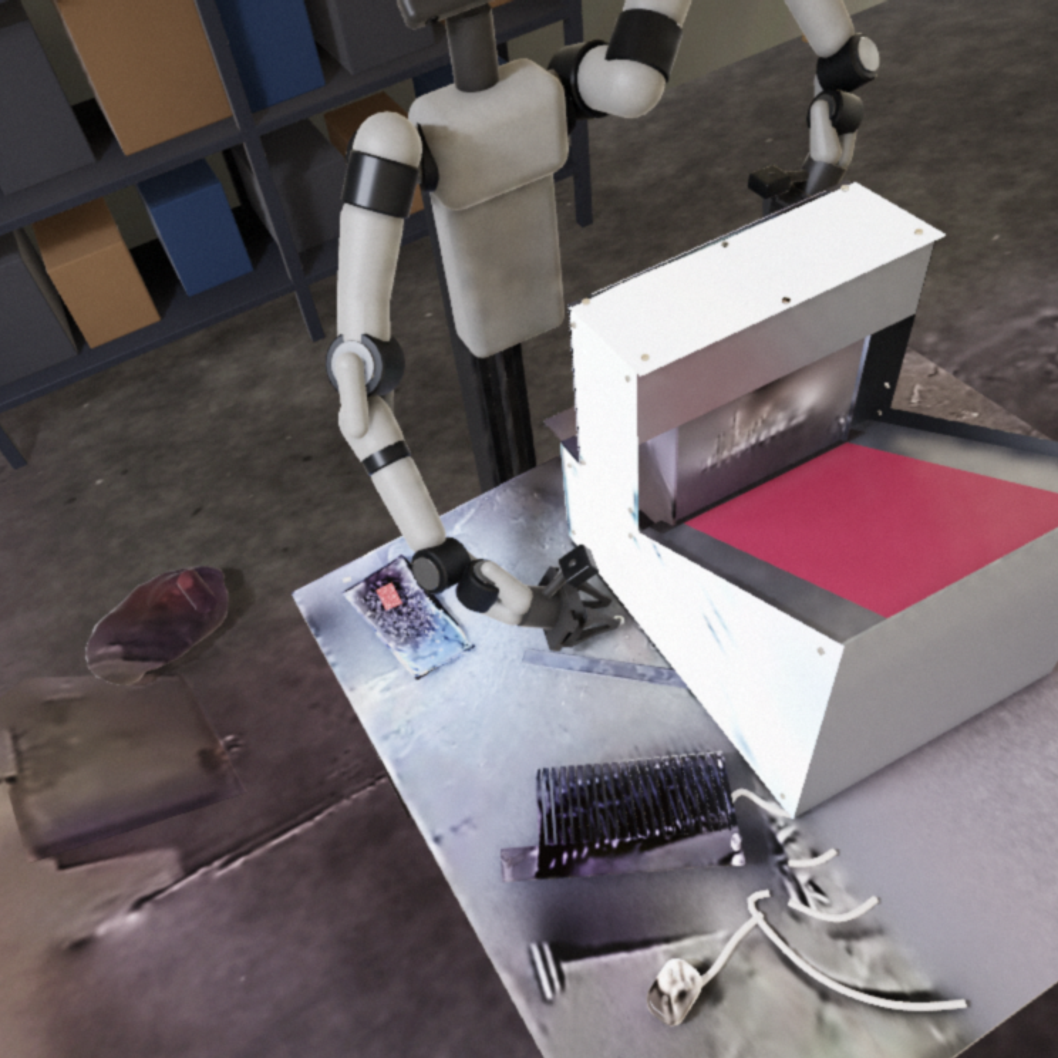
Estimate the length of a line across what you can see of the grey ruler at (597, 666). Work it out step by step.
Actual span ≈ 21.6 cm
Edge pixels: (523, 656), (682, 679)
Span in pixels = √((682 − 523)² + (679 − 656)²) = 161 px
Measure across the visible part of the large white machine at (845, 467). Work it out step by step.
Actual span ≈ 64.6 cm
Edge pixels: (679, 255), (1020, 689)
Span in pixels = √((1020 − 679)² + (689 − 255)²) = 552 px
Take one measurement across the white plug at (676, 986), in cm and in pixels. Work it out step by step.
Actual span ≈ 6.4 cm
Edge pixels: (657, 1018), (690, 965)
Span in pixels = √((690 − 657)² + (1018 − 965)²) = 62 px
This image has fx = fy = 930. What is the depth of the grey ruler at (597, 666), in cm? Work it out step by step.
Distance from the camera = focal length × actual span / span in pixels = 930 × 21.6 / 161 = 124.8 cm
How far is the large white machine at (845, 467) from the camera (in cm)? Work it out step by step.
Distance from the camera = focal length × actual span / span in pixels = 930 × 64.6 / 552 = 108.8 cm
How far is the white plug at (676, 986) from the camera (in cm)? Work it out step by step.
Distance from the camera = focal length × actual span / span in pixels = 930 × 6.4 / 62 = 96.0 cm
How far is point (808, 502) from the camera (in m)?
1.115
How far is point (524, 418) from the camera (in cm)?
180.4
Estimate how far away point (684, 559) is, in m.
1.058
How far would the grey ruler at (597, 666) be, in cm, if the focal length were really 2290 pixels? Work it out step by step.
Distance from the camera = focal length × actual span / span in pixels = 2290 × 21.6 / 161 = 307.2 cm
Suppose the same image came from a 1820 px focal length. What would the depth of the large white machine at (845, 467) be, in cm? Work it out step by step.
Distance from the camera = focal length × actual span / span in pixels = 1820 × 64.6 / 552 = 213.0 cm
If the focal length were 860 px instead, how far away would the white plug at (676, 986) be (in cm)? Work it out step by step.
Distance from the camera = focal length × actual span / span in pixels = 860 × 6.4 / 62 = 88.8 cm
